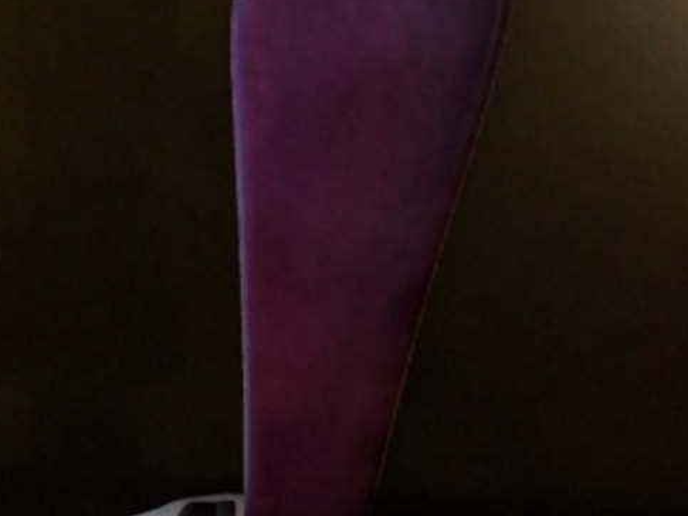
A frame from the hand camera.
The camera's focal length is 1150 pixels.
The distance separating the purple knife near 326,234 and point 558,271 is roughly 7.5 cm.
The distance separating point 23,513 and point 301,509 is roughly 8.4 cm.
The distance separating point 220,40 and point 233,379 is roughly 5.5 cm.
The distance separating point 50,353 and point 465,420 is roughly 6.7 cm.
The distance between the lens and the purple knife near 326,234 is 11.3 cm.
